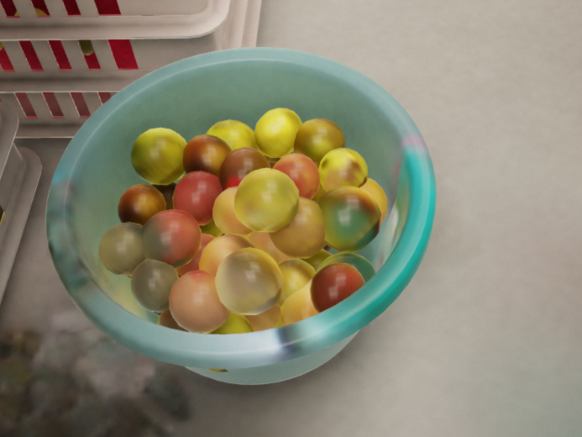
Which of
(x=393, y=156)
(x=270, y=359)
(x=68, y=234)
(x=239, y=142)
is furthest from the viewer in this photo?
(x=239, y=142)

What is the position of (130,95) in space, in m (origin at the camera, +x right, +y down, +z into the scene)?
(-0.098, -0.075, 0.516)

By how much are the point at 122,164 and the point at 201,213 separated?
0.221 feet

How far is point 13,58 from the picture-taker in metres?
0.587

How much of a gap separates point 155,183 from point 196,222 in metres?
0.053

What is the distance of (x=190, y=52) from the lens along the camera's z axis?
572mm

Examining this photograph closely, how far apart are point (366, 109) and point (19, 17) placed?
0.239 meters

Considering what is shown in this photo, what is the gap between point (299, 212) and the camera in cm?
47.2

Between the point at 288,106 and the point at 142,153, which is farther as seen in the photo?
the point at 288,106

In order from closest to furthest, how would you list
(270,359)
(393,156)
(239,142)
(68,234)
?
(270,359), (68,234), (393,156), (239,142)

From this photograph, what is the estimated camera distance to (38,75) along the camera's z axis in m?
0.598

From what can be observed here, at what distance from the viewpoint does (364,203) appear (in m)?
0.473

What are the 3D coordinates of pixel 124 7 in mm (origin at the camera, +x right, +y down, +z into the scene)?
(-107, -136, 543)

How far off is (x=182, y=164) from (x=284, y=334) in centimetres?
15.2

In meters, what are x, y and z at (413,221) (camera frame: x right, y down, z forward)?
(0.065, 0.002, 0.443)

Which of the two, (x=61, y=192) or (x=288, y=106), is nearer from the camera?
(x=61, y=192)

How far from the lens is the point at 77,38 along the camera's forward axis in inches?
21.73

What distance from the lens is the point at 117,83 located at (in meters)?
0.592

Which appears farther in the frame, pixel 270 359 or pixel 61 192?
pixel 61 192

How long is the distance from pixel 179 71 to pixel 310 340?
20.5cm

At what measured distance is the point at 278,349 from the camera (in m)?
0.408

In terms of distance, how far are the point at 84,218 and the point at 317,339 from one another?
0.532 feet

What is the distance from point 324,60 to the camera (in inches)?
20.45
